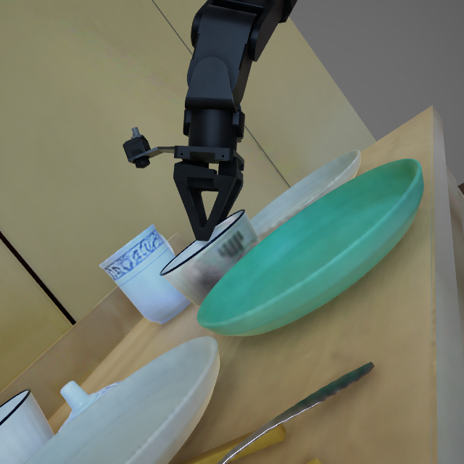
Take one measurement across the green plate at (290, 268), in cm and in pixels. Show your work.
Real size ~ 16.6 cm
Opposite edges: (210, 331), (423, 179)
Apparent size = sqrt((423 - 210)**2 + (331 - 179)**2) = 262 px
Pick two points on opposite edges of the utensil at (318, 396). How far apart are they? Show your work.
Real size ~ 7.6 cm
Opposite edges: (221, 458), (372, 363)
Apparent size = sqrt((372 - 221)**2 + (458 - 363)**2) = 178 px
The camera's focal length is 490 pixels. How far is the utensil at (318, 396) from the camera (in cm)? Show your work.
Depth = focal length * real size / apparent size = 490 * 7.6 / 178 = 20.9 cm
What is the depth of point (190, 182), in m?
0.545
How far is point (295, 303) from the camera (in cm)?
28.7
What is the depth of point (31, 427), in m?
0.408
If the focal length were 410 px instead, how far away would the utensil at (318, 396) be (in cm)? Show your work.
Depth = focal length * real size / apparent size = 410 * 7.6 / 178 = 17.5 cm
